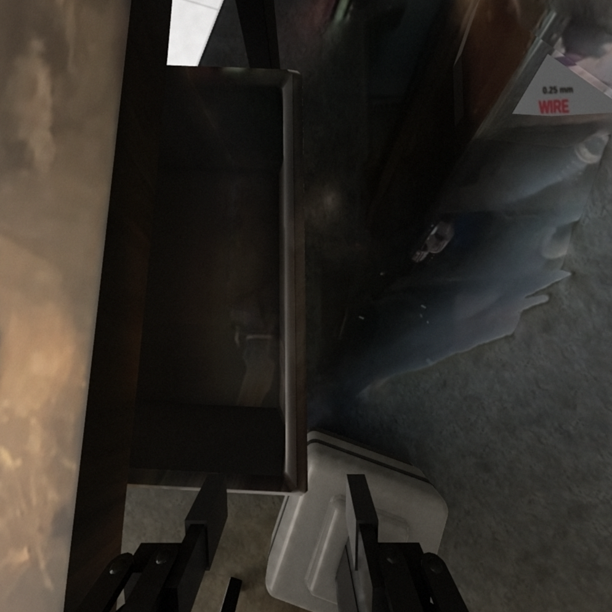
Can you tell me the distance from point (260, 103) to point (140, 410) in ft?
1.055

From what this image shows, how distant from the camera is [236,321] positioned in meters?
0.264

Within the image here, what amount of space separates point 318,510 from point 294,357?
932 millimetres

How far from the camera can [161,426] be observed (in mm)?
221

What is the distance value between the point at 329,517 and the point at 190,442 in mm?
859

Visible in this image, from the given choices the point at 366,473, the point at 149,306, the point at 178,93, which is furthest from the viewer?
the point at 366,473

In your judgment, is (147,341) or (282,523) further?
(282,523)

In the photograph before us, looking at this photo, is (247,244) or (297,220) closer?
(297,220)

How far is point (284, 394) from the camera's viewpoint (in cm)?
24.4

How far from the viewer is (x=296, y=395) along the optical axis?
162 mm

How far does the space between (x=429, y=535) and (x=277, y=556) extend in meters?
0.534

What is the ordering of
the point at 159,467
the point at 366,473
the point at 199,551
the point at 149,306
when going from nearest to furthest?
the point at 199,551, the point at 159,467, the point at 149,306, the point at 366,473

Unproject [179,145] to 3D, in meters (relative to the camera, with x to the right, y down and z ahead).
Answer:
(-0.139, -0.176, 0.252)

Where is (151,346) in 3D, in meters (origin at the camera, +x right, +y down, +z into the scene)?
(-0.176, 0.047, 0.262)

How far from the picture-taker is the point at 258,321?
0.865 ft

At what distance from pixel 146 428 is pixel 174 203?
24.4cm

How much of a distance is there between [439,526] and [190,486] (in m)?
1.064

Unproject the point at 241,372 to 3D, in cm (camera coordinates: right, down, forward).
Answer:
(-7.3, 7.5, 26.0)

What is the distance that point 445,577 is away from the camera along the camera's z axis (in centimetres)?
5.7

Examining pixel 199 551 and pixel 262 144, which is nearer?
pixel 199 551

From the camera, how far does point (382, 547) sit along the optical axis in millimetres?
63

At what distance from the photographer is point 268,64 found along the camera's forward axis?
534 mm

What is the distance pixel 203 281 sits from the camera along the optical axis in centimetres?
26.7
